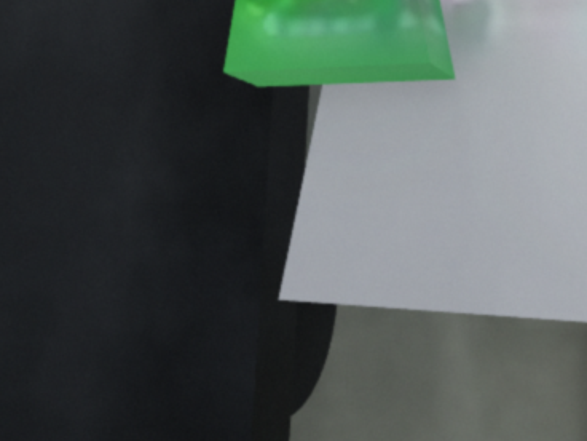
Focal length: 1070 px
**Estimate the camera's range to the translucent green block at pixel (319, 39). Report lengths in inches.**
Roughly 12.6 inches

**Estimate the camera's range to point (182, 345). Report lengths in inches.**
Roughly 16.9 inches

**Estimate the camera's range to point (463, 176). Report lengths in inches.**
Roughly 12.8 inches

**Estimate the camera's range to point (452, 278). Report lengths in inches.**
Roughly 12.7 inches

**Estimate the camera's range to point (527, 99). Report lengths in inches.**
Roughly 12.5 inches

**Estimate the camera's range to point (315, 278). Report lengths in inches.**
Roughly 13.4 inches

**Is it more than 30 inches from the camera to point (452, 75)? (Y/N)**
N

